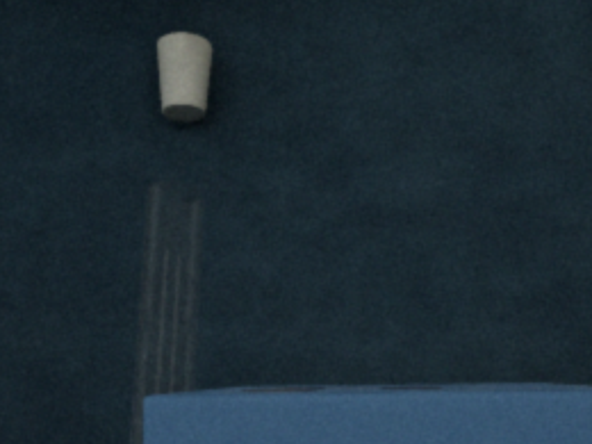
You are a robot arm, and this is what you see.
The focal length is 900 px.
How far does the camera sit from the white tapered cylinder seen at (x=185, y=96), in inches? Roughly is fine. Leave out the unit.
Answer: 13
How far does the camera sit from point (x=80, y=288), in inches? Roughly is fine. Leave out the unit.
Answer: 13
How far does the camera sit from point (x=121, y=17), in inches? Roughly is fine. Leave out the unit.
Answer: 14
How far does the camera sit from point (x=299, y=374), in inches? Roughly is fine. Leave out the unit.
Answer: 12
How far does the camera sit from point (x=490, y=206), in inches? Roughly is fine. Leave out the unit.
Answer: 13
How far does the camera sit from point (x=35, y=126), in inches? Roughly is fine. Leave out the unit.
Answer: 14
